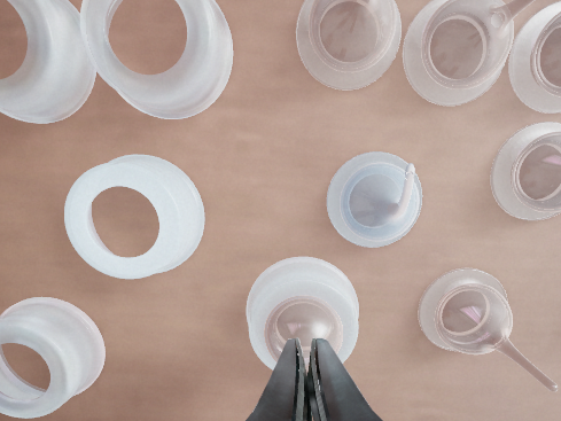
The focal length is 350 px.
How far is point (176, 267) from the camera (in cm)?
13.5
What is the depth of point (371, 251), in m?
0.13
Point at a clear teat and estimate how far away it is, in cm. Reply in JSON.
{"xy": [560, 38], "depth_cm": 10.4}
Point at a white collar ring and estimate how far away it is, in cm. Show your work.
Pixel: (184, 200)
Edge pixels: (111, 160), (157, 272)
Span in the image = √((157 - 111)² + (272 - 160)²) = 121 px
True span ≈ 3.8 cm
Distance from the camera = focal length · true span / span in the image = 350 · 3.8 / 121 = 11.0 cm
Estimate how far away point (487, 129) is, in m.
0.12
